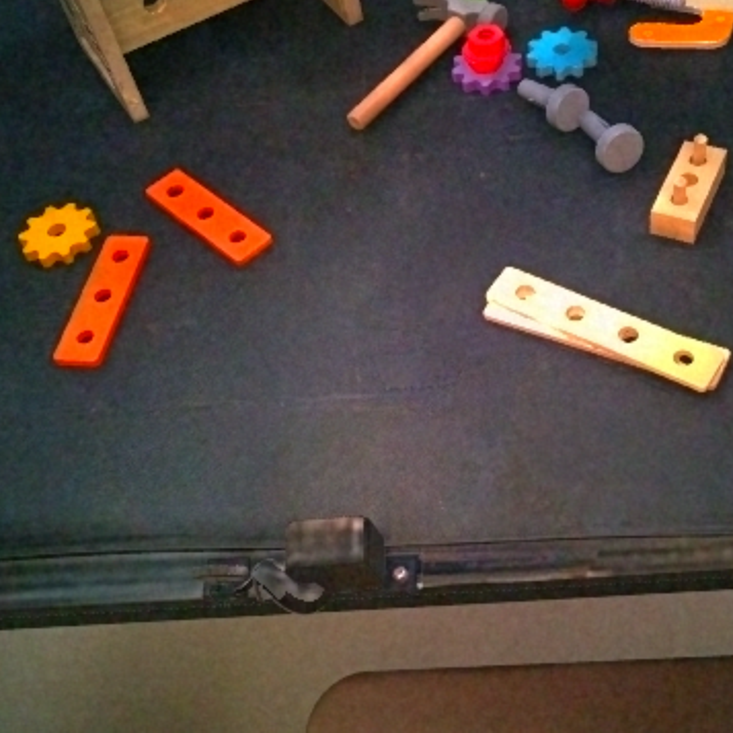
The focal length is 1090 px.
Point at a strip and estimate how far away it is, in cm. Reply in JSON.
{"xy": [111, 280], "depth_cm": 73.3}
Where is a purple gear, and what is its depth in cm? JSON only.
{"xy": [495, 79], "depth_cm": 81.7}
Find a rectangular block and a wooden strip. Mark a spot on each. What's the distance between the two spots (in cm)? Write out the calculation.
Rectangular block: at (684, 194), depth ≈ 69.5 cm
Wooden strip: at (551, 302), depth ≈ 67.6 cm
Difference across the image ≈ 11.2 cm
Depth difference = 69.5 - 67.6 = 1.9 cm
Total distance = sqrt(difference across the image^2 + depth difference^2) = sqrt(11.2^2 + 1.9^2) = 11.4 cm
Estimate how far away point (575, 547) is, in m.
0.586
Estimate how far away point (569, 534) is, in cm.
58.9
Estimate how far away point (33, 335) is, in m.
0.718
